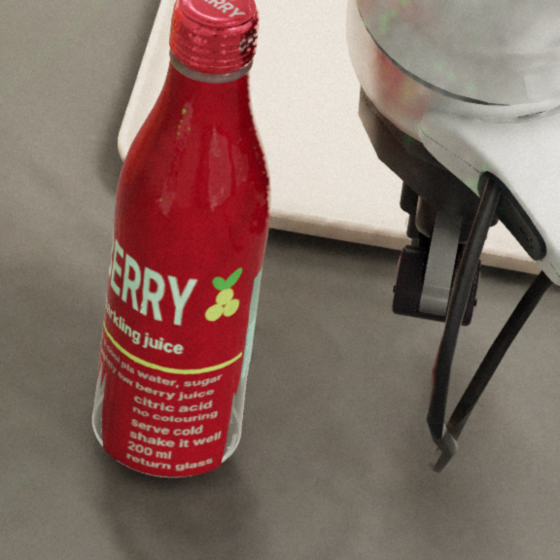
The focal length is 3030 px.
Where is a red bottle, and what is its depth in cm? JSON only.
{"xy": [158, 366], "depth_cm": 103.3}
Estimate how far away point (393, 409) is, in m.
1.10
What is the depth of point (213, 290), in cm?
101.2
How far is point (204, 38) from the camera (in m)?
0.96
